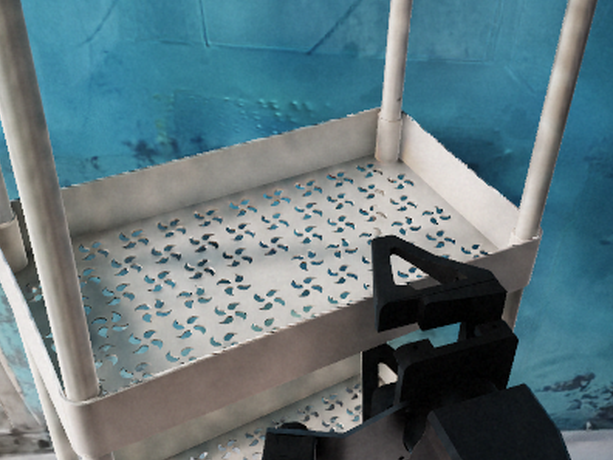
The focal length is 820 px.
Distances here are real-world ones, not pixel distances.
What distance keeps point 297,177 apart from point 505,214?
0.170m

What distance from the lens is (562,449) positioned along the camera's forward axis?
0.367m

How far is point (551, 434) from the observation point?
0.374 m

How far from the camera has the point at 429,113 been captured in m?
0.741

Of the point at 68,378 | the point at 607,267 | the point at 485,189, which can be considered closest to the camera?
the point at 68,378

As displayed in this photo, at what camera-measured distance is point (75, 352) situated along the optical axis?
39.7cm

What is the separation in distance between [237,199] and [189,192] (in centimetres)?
3.7

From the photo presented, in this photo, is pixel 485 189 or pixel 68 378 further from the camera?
pixel 485 189

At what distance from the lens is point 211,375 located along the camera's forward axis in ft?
1.474

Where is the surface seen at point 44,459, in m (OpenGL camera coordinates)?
(-0.340, -0.300, -1.102)

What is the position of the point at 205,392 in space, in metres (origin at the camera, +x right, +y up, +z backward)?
(-0.055, -0.089, -0.454)

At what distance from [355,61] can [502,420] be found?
40.5 cm

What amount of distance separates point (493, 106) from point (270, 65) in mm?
201

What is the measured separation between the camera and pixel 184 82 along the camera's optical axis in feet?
2.382

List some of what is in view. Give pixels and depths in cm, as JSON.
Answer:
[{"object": "white pole", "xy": [578, 28], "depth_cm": 44.4}]

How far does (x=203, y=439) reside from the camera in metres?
0.774

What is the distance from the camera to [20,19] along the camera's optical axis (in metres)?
0.302

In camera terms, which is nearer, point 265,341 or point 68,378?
point 68,378
